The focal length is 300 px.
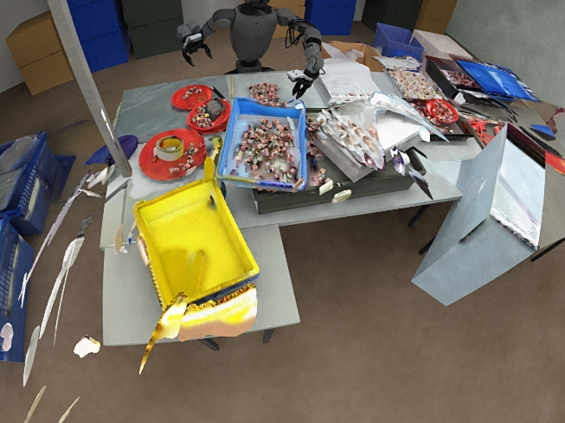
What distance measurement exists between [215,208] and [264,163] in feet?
0.647

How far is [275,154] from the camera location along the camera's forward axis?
0.861 metres

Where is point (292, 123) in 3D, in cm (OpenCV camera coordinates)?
(3.5, -29.1, 94.4)

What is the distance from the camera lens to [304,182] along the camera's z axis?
2.608ft

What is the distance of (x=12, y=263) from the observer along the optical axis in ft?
4.057

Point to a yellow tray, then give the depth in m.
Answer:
(179,255), 0.788 m

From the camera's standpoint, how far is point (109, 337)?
2.234 feet

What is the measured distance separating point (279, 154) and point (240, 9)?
2.526ft

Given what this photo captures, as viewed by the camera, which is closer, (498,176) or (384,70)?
(498,176)

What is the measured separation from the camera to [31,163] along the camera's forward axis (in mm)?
1457

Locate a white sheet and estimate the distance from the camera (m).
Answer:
(344, 73), 1.399 m

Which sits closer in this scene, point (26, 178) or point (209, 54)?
point (209, 54)

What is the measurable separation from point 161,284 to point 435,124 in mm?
1335

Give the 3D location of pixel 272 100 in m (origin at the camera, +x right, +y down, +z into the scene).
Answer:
(-0.039, -0.489, 1.243)

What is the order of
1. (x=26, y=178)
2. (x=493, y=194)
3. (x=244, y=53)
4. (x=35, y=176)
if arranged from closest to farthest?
(x=493, y=194), (x=244, y=53), (x=26, y=178), (x=35, y=176)

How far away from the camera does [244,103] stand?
3.201 ft

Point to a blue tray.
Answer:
(251, 142)

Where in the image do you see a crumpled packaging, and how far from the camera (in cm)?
(362, 133), 89.2 cm

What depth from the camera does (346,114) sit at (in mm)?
930

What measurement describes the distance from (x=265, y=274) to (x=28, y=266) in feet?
5.687

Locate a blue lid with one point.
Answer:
(487,73)

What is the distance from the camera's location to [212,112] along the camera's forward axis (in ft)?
3.620
